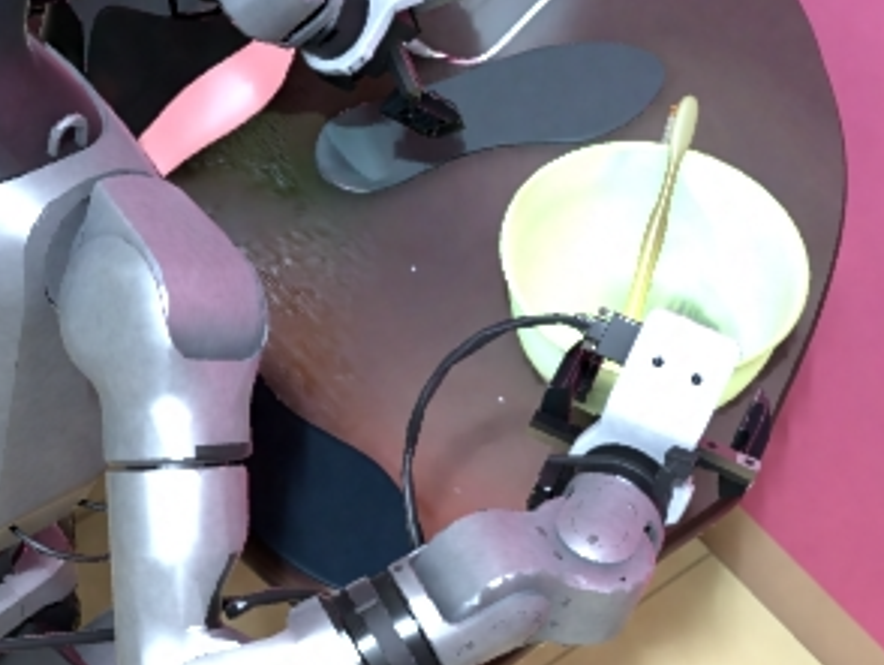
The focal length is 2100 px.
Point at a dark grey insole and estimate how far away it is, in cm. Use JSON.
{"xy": [560, 109], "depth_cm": 145.6}
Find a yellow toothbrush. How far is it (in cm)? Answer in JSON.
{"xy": [653, 239], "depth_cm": 132.3}
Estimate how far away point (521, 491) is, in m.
1.302
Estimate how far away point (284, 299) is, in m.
1.376
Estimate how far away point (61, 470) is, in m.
1.104
